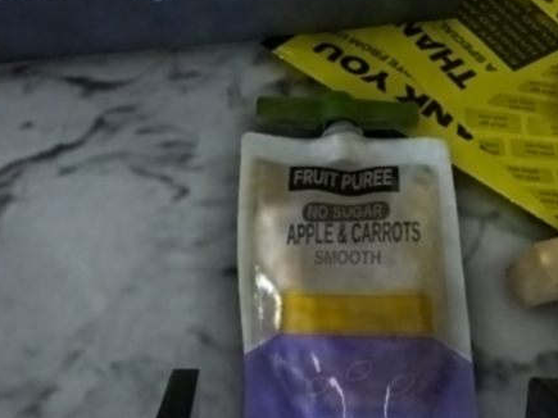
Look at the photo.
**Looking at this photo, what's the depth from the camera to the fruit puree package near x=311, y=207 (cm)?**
19.4 centimetres

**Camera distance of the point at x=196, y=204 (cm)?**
21.9 centimetres

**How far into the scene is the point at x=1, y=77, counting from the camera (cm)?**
24.1 centimetres

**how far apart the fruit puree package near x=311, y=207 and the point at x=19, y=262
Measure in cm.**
10.5 centimetres

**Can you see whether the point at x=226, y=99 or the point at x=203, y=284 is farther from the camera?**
The point at x=226, y=99

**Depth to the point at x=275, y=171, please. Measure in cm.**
20.9 centimetres

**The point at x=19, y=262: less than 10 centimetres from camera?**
No

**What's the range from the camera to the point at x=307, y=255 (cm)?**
18.4 centimetres

